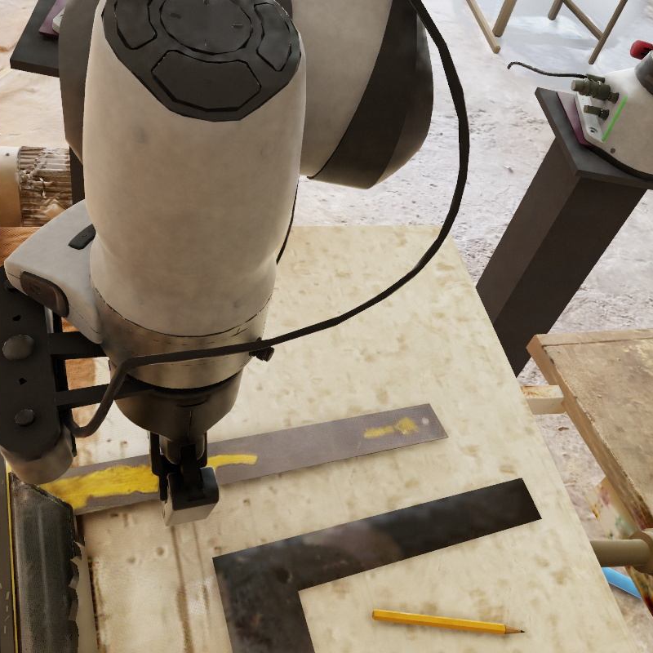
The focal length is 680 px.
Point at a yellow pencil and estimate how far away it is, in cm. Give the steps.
Pixel: (487, 628)
Edges: (372, 614), (525, 631)
Size in the image = √((525 − 372)² + (631 − 614)²) = 154 px
Physical size ≈ 11.9 cm
Depth = focal length × physical size / size in the image = 680 × 11.9 / 154 = 52.5 cm
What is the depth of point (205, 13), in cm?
24.0
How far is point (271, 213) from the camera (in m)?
0.274
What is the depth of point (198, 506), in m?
0.401
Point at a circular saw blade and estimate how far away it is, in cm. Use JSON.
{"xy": [86, 629], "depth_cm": 40.6}
